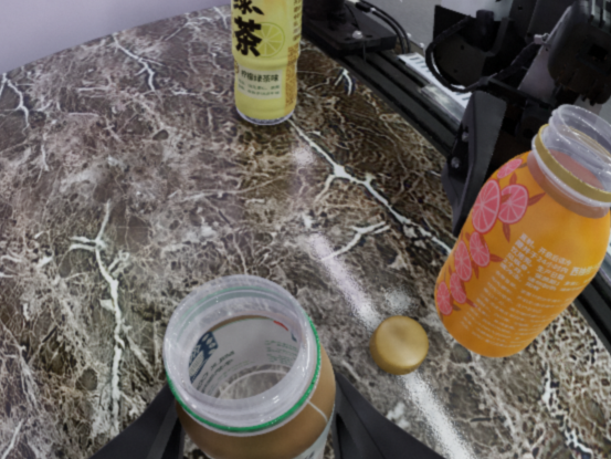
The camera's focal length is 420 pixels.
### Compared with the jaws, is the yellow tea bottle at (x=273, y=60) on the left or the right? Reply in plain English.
The yellow tea bottle at (x=273, y=60)? right.

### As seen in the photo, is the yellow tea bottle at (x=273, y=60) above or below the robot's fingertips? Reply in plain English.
In the photo, the yellow tea bottle at (x=273, y=60) is above the robot's fingertips.

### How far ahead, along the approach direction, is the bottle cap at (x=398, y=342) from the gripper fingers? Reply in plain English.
Roughly 98 millimeters.

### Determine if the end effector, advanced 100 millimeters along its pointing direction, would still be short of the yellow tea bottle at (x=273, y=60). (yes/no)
yes

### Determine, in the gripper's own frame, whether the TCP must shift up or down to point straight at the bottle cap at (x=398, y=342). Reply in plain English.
Move down.

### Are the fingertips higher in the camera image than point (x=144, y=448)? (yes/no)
Yes.

